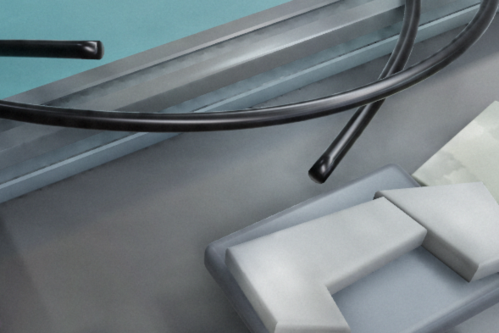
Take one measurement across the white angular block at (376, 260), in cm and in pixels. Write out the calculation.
Physical size ≈ 6.7 cm
Opposite edges: (249, 330), (493, 196)
Apparent size = √((493 - 249)² + (330 - 196)²) = 278 px
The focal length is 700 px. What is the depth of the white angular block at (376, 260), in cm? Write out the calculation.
Distance = focal length × physical size / apparent size = 700 × 6.7 / 278 = 16.9 cm
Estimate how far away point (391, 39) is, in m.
0.235
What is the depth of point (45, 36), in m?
0.245
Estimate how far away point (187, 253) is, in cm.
19.0
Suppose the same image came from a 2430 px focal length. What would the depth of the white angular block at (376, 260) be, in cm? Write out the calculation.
Distance = focal length × physical size / apparent size = 2430 × 6.7 / 278 = 58.6 cm
